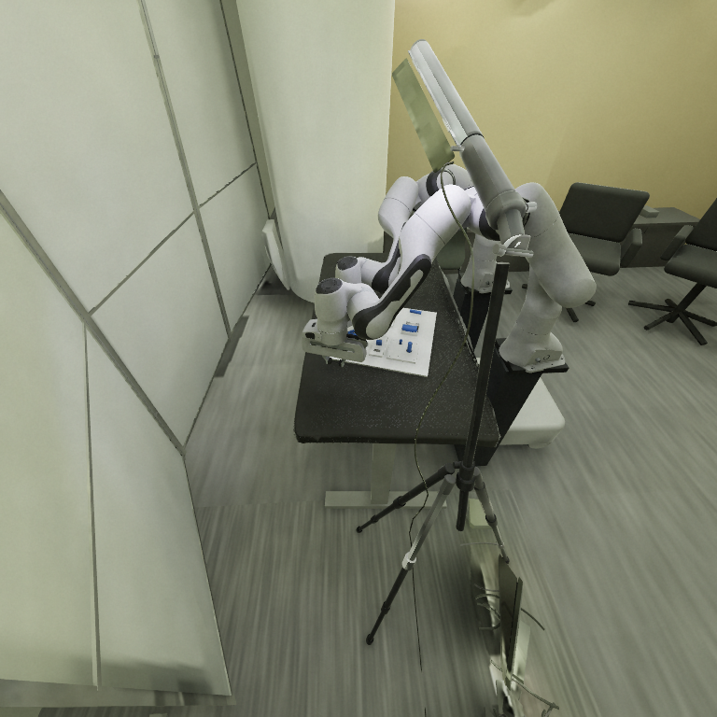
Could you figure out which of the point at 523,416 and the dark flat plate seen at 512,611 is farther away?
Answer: The point at 523,416
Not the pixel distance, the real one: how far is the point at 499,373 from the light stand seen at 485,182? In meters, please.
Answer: Roughly 0.813 meters
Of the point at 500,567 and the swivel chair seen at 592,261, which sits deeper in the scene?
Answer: The swivel chair seen at 592,261
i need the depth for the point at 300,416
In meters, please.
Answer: Roughly 0.981 meters
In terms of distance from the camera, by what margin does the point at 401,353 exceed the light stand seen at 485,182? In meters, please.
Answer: Roughly 0.661 meters
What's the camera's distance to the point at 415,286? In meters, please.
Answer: Roughly 0.771 meters
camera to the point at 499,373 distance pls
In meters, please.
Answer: Roughly 1.164 meters
